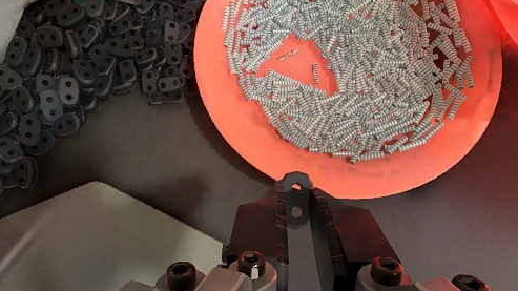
[request] In the approach direction, what's the distance between the fingertips and the orange dish seen at (219, 81)? (in cm) Format: JSON
[reply] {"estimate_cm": 11}
[request] If the jaws kept going straight ahead, would they pass within 2.9 cm of the orange dish seen at (219, 81)? Format: JSON
[reply] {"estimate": false}
